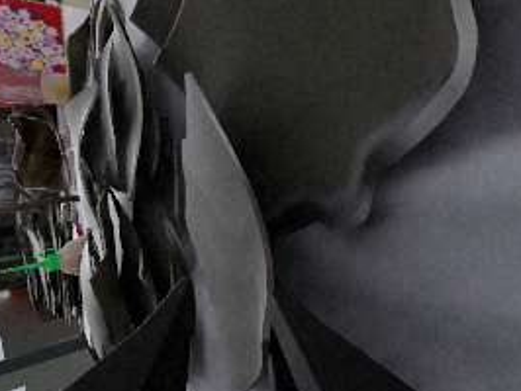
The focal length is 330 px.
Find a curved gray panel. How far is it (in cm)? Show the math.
Location: (237, 255)
Opposite edges: (190, 72), (261, 379)
Apparent size = √((261 − 190)² + (379 − 72)²) = 315 px
Actual size ≈ 12.5 cm
Distance = focal length × actual size ÷ apparent size = 330 × 12.5 ÷ 315 = 13.1 cm
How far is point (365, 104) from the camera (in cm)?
10.0
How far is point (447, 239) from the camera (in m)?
0.095
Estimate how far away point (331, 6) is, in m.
0.103
